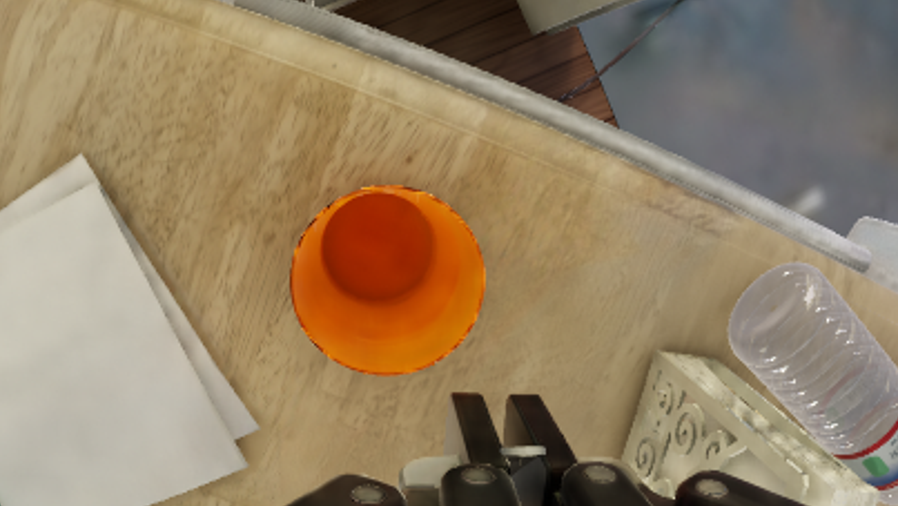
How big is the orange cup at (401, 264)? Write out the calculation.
Real span ~ 7.7 cm
Edge pixels: (318, 348), (455, 211)
Span in pixels = sqrt((455 - 318)**2 + (348 - 211)**2) = 194 px
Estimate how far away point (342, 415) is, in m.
0.412
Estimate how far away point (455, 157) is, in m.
0.386
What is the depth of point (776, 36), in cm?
126.0
